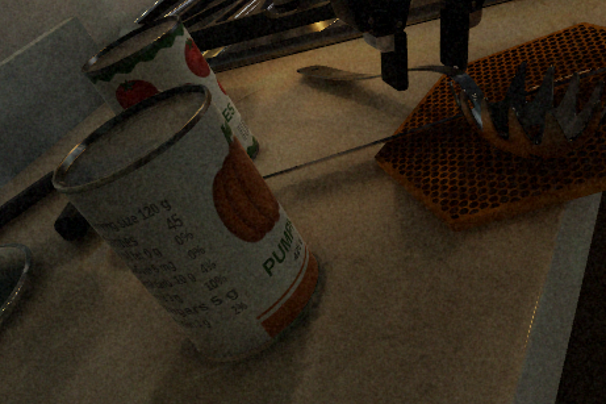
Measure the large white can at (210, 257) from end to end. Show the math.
Real span ~ 13.5 cm
Edges: (115, 114), (269, 346)
Span in the image = sqrt((269 - 115)**2 + (346 - 114)**2) = 278 px
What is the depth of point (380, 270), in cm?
31.6
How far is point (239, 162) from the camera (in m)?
0.286
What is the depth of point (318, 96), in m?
0.526
